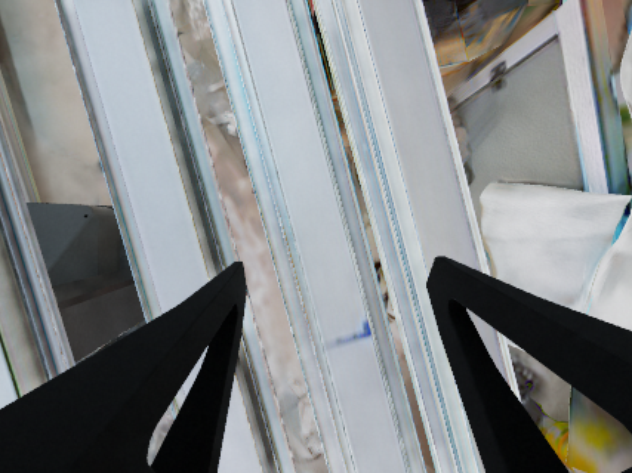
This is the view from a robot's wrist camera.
What distance separates the long white profile seen at x=259, y=96 from the camera (mm)? Use a full sentence.

The range from the camera to the long white profile seen at x=259, y=96 is 208 mm.

depth of pixel x=557, y=469
Use mm. Use a full sentence.

From the viewpoint of this photo, pixel x=557, y=469 is 67 mm away.

Which is nearer to the camera, would you say: pixel x=363, y=290 or pixel x=88, y=325? Use a full sentence.

Comparing how far pixel x=363, y=290 and pixel x=88, y=325 are from the camera, the nearer is pixel x=363, y=290.

What's the camera depth reading for pixel x=419, y=111 (mm)? Use a full sentence.

The picture puts pixel x=419, y=111 at a depth of 205 mm.

Distance of the long white profile seen at x=259, y=96 relative to pixel x=261, y=56 (mm)? Use a full sentence.

Going straight from pixel x=261, y=56 to the long white profile seen at x=259, y=96 covers 31 mm.

Could you estimate how far pixel x=166, y=272 is from the camera (mm)? Use a full sentence.

Pixel x=166, y=272 lies at roughly 201 mm from the camera.

Depth of pixel x=5, y=401 from the viewer (mm)? Use a full sentence.

The depth of pixel x=5, y=401 is 184 mm.

In three-dimensional space, how far apart are pixel x=88, y=325 and pixel x=557, y=469 (mm)? Use a full sentence.

Between pixel x=88, y=325 and pixel x=557, y=469, the distance is 638 mm.

